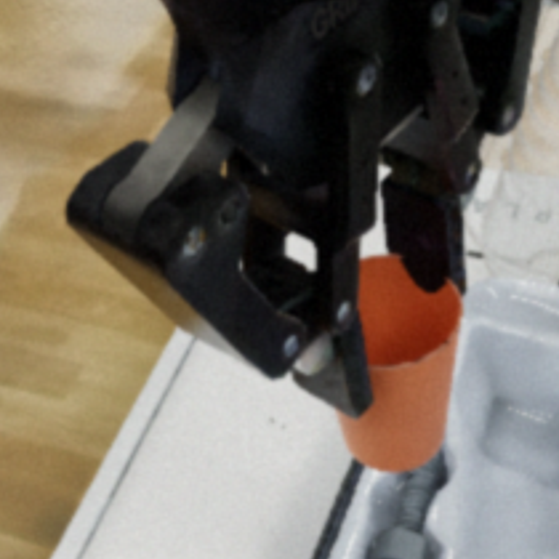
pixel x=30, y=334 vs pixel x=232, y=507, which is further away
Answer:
The more distant is pixel x=30, y=334.
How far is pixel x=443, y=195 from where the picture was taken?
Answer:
About 27.6 cm.
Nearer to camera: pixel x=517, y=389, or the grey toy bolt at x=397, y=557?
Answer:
The grey toy bolt at x=397, y=557 is nearer.
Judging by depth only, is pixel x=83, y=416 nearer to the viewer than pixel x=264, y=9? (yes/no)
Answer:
no
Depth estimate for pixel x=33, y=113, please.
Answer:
80.3 cm.
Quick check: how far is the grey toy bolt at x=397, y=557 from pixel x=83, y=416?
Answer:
roughly 30.7 cm
